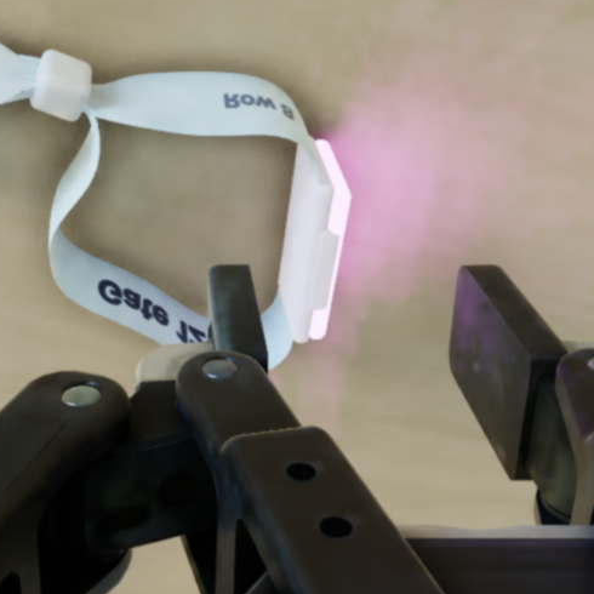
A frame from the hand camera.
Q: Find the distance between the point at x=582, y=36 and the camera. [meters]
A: 0.20m, roughly.
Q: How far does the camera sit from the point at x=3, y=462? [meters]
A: Somewhere near 0.10m.
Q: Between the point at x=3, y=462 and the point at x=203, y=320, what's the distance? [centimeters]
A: Somewhere around 13cm.
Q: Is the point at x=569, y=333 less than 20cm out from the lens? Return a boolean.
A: false
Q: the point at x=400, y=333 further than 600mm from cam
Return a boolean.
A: false
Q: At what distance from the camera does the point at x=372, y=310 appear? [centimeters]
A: I'd say 24cm.
